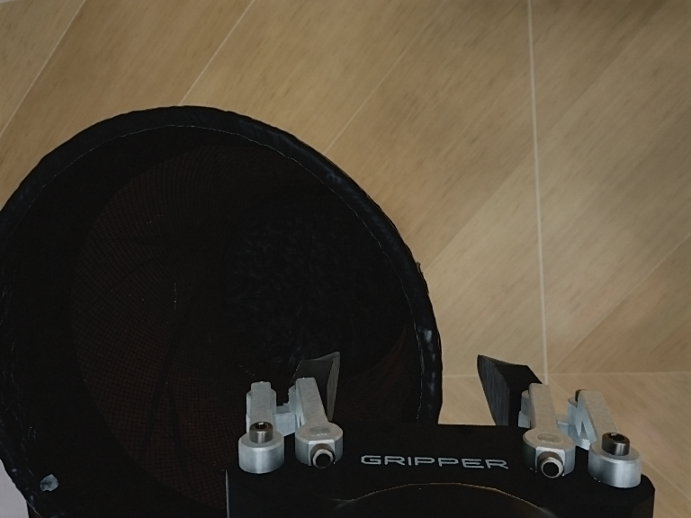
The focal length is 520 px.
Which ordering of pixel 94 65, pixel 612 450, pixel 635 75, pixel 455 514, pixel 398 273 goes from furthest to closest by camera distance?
1. pixel 94 65
2. pixel 635 75
3. pixel 398 273
4. pixel 612 450
5. pixel 455 514

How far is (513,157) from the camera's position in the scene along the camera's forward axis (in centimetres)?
44.9

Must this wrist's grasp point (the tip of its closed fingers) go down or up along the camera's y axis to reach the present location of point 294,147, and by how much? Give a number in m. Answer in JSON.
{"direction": "up", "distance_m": 0.090}

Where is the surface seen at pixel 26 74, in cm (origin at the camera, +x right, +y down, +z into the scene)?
(-32.8, -19.0, 53.1)

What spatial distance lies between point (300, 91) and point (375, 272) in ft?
0.593

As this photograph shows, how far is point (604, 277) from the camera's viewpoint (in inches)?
17.52

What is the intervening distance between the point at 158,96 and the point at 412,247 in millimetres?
288

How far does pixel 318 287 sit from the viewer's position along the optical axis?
1.579ft

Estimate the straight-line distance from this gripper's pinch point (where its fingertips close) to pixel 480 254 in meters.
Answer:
0.255

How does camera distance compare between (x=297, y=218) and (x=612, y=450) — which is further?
(x=297, y=218)

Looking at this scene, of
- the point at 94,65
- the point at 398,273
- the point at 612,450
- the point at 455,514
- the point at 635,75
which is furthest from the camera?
the point at 94,65

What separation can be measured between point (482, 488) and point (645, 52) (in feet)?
1.475

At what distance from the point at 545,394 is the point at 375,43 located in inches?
15.50

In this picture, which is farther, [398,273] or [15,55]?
[15,55]

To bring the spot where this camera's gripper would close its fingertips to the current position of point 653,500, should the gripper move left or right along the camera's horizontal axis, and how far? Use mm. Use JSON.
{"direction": "right", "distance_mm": 36}

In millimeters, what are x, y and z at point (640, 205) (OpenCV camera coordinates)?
(247, -45, 433)

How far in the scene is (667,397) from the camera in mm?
446

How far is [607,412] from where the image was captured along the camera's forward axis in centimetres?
13.0

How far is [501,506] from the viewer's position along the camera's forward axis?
0.272 ft

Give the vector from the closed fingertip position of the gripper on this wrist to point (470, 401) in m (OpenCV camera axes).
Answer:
(0.088, 0.088, 0.249)

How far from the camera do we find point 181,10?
492 millimetres

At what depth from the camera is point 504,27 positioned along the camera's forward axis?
1.439 feet

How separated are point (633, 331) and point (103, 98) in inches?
21.39

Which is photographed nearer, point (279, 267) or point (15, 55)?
point (279, 267)

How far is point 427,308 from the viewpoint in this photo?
0.707 feet

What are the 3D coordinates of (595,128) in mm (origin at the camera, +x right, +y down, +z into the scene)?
(209, -110, 434)

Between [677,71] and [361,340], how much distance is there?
34.4 centimetres
